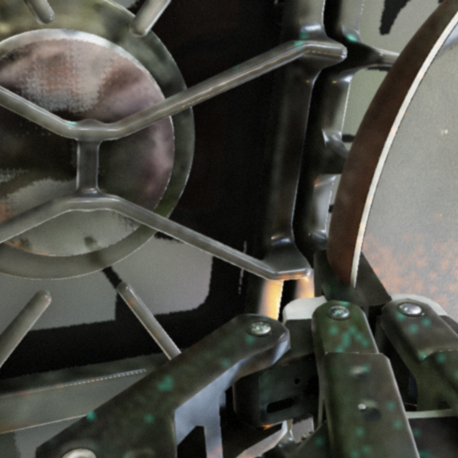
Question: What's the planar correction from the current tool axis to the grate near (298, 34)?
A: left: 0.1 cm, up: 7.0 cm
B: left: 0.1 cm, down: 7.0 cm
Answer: A

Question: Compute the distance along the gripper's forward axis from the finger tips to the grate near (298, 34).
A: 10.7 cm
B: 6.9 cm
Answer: A

